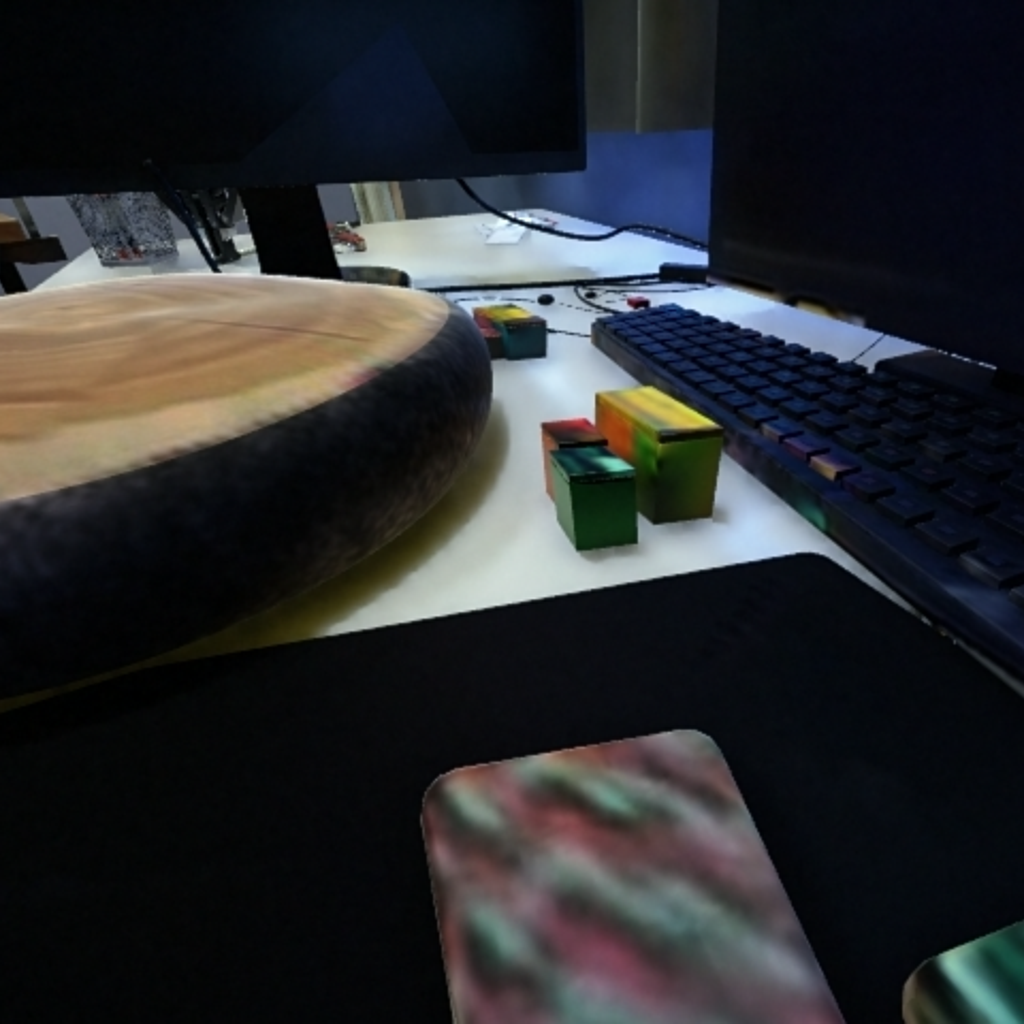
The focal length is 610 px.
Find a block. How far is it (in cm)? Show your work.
Position in the image: (600, 478)
Edges: (590, 448), (602, 547)
Apparent size = √((602 − 590)² + (547 − 448)²) = 100 px
Actual size ≈ 3.9 cm
Distance = focal length × actual size ÷ apparent size = 610 × 3.9 ÷ 100 = 23.8 cm
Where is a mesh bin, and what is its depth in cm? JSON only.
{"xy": [109, 261], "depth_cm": 78.3}
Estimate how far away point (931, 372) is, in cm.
35.8
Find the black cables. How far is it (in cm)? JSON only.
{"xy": [677, 272], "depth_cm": 61.0}
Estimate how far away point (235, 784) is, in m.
0.157
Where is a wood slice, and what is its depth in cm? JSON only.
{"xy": [233, 457], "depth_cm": 18.3}
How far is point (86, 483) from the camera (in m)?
0.167
